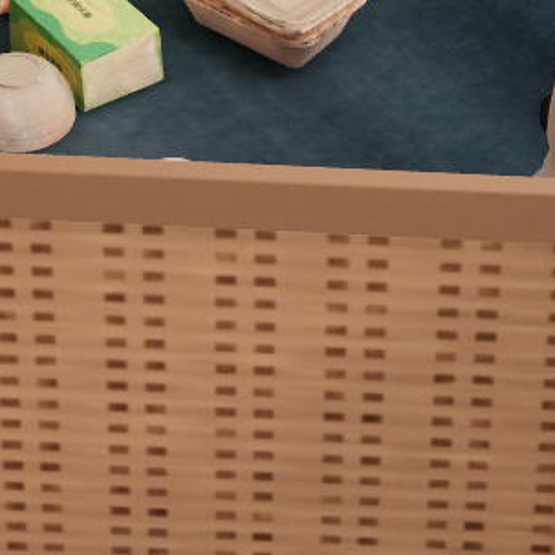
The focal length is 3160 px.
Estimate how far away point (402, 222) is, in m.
1.668
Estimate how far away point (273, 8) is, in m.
3.194
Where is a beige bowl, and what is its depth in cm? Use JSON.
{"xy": [8, 119], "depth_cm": 311.5}
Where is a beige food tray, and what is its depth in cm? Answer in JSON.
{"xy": [202, 10], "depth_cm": 325.8}
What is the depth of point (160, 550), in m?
1.845
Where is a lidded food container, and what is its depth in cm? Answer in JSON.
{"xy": [323, 28], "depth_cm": 319.6}
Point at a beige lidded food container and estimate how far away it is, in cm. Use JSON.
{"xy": [306, 30], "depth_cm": 317.4}
